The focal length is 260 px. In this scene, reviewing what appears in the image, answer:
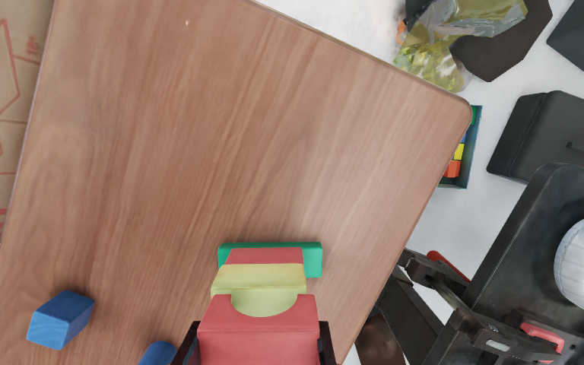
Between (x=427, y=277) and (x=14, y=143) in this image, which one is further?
(x=427, y=277)

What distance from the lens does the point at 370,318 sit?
1074mm

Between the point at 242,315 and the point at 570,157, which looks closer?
the point at 242,315

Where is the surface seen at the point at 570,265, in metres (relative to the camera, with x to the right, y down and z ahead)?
(0.238, 0.071, 0.218)

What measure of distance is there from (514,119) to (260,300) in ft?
3.81

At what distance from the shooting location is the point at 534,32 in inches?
33.18

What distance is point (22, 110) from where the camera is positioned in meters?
0.22

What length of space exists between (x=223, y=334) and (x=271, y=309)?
0.04 m

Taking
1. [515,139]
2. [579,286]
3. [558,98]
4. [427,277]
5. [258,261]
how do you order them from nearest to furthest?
[258,261] → [579,286] → [427,277] → [558,98] → [515,139]

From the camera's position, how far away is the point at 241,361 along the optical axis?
0.13 meters

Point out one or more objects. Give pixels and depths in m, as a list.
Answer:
- red-orange rectangular block (290,253): 0.205 m
- blue block (61,329): 0.210 m

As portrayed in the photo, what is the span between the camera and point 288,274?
0.566 feet

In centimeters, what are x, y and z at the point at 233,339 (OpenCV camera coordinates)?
(-2.9, 7.6, 12.4)

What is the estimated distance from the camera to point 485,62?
881 millimetres

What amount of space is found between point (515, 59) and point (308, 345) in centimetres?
119.1

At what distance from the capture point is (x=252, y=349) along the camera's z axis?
125 millimetres

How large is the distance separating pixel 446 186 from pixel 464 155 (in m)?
0.13

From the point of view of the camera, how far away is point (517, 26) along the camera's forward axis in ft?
2.73
